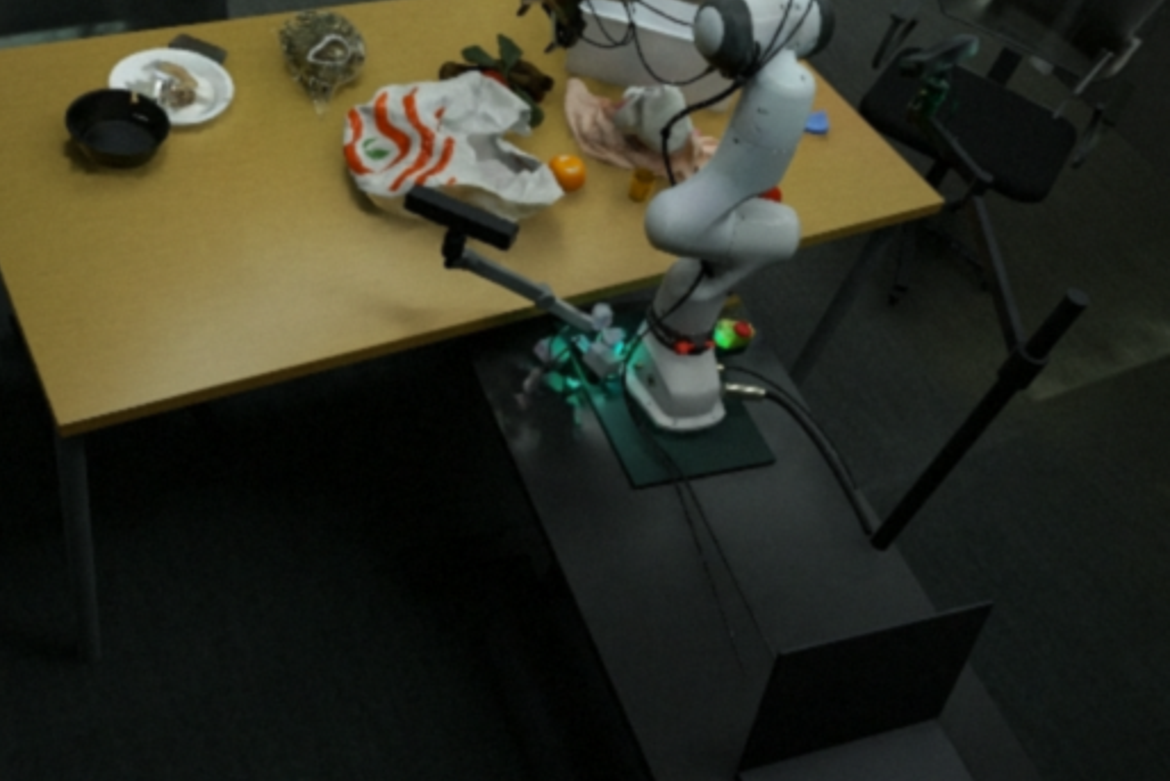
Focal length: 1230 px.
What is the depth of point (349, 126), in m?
2.27
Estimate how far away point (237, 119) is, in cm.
233.5
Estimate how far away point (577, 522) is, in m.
2.03
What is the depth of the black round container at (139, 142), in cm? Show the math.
Real size ≈ 17.7 cm
Edges: (68, 128), (170, 128)
Size in pixels = 170 − 68 = 102 px
Distance = focal length × real size / size in pixels = 1230 × 17.7 / 102 = 213.4 cm
